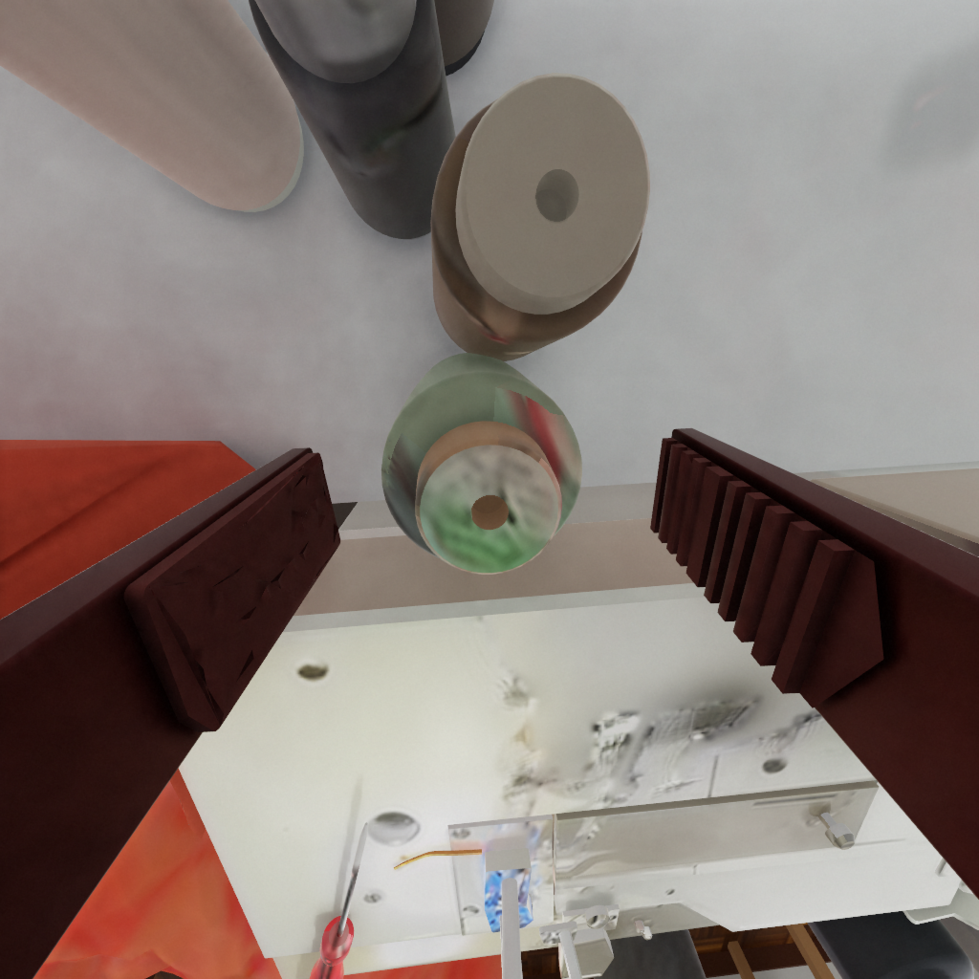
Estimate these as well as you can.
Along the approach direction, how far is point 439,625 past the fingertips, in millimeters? ~8 mm
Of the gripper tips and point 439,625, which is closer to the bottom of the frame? Point 439,625
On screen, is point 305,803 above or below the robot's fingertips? Below
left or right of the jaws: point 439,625 Left
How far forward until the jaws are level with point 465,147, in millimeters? ~15 mm
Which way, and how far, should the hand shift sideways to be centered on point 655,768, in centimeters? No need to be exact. 6 cm to the right
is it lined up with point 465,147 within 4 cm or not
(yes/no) No
